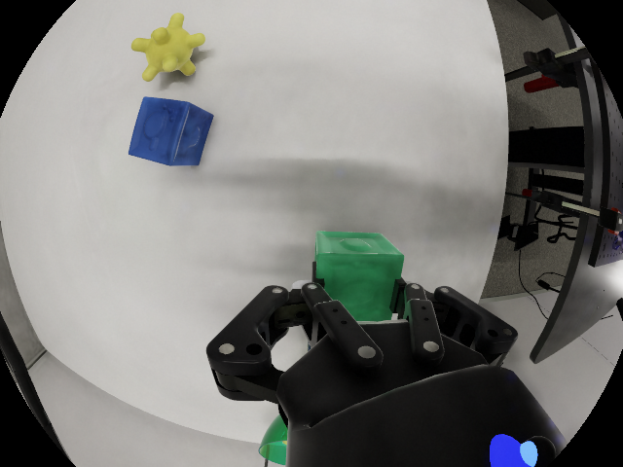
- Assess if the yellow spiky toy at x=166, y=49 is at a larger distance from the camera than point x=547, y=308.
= No.
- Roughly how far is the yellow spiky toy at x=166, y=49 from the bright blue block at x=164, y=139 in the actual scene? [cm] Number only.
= 9.0
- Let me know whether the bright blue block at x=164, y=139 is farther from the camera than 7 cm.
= Yes.
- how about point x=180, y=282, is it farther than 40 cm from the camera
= No.
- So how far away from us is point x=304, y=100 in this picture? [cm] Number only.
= 19.1
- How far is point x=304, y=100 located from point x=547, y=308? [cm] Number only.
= 165.8
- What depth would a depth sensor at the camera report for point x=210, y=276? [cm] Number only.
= 23.7
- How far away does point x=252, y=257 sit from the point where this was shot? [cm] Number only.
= 23.1
